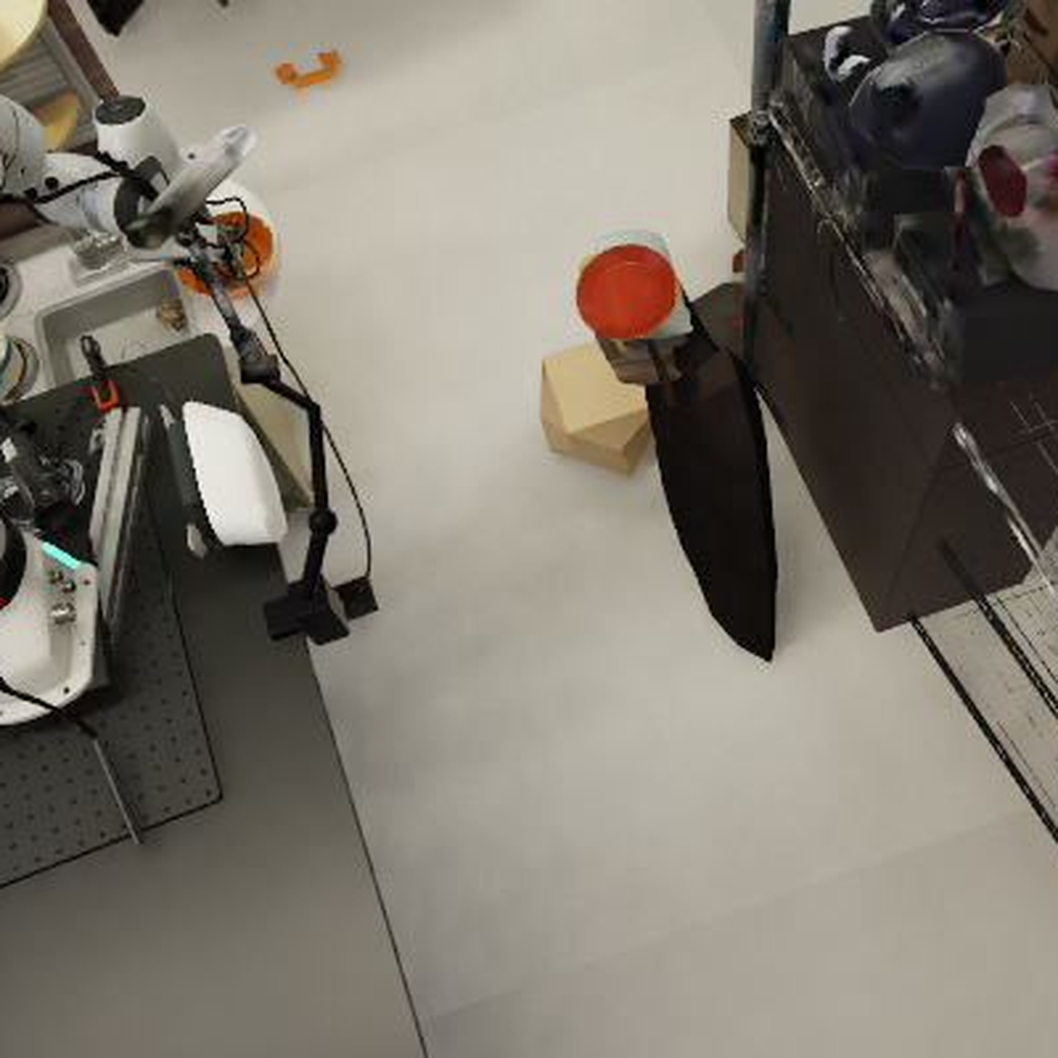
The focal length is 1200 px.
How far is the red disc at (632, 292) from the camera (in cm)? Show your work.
True span ≈ 14.0 cm
Edges: (577, 292), (677, 292)
Span in the image = 677 − 577 = 100 px
Distance = focal length × true span / span in the image = 1200 × 14.0 / 100 = 168.0 cm
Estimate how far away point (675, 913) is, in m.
1.97
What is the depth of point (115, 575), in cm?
144.5
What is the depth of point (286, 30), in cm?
297.9
